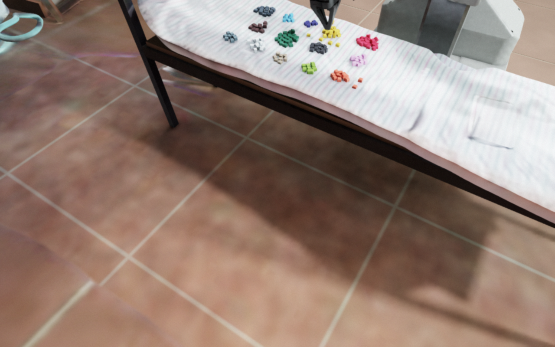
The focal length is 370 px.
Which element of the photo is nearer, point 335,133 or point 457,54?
point 335,133

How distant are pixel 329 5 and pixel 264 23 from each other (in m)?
0.230

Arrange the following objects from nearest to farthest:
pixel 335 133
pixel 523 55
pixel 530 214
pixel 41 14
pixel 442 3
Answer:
pixel 530 214, pixel 335 133, pixel 442 3, pixel 523 55, pixel 41 14

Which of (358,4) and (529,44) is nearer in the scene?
(529,44)

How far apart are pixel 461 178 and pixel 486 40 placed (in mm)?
744

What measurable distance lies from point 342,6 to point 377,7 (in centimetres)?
19.8

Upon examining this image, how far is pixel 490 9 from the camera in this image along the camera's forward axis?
124.9cm

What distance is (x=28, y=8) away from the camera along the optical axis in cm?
203.1

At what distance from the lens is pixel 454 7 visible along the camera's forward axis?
1.136 metres

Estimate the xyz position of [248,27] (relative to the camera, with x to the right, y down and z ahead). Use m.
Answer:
(-0.081, -0.413, 1.055)

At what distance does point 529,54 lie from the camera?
1831 millimetres

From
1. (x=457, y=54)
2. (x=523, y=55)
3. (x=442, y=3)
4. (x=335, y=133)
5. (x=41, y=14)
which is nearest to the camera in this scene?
(x=335, y=133)

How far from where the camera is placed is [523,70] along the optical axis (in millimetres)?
1742

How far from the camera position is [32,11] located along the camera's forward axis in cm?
203.6

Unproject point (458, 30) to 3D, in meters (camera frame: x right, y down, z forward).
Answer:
(0.572, -0.451, 1.180)

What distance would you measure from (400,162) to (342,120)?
0.169 meters

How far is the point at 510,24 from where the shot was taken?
1.269 metres

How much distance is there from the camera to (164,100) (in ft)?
4.456

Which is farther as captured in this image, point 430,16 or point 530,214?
point 430,16

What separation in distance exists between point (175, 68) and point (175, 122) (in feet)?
1.218

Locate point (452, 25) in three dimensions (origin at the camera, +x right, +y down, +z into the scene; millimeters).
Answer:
(548, -465, 1174)

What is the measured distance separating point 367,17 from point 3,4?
5.975 ft

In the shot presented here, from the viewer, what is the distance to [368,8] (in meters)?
2.125
